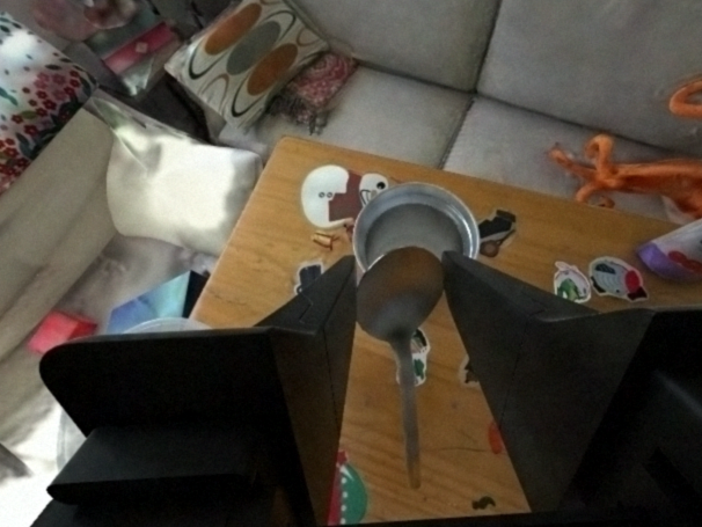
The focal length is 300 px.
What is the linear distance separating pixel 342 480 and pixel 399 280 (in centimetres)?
27.1

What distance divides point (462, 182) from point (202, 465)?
39.4cm

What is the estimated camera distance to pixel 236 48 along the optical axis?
1.007m

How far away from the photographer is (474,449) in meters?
0.281

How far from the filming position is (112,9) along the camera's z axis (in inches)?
42.38

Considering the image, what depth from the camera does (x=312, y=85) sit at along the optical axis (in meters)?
1.111

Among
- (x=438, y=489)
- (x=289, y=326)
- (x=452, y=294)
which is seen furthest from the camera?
(x=438, y=489)

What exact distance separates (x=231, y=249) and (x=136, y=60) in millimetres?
1206

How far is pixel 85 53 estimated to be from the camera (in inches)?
47.24

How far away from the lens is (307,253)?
1.219ft

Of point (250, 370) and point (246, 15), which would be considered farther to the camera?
point (246, 15)

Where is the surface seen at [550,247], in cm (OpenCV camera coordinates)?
(23.5, -1.9, 33.1)

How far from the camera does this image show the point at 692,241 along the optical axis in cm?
25.4

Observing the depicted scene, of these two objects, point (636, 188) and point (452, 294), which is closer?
point (452, 294)

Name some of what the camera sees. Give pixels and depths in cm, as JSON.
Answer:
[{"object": "patterned cushion", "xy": [265, 49], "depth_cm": 103.1}, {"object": "red patterned cloth", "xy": [335, 64], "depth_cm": 113.4}, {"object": "spoon", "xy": [387, 294], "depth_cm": 11.4}]

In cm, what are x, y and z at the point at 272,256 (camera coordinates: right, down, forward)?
(-9.2, -0.9, 37.6)

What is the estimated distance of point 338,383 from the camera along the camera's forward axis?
7.5cm

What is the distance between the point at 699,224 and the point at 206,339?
389 millimetres
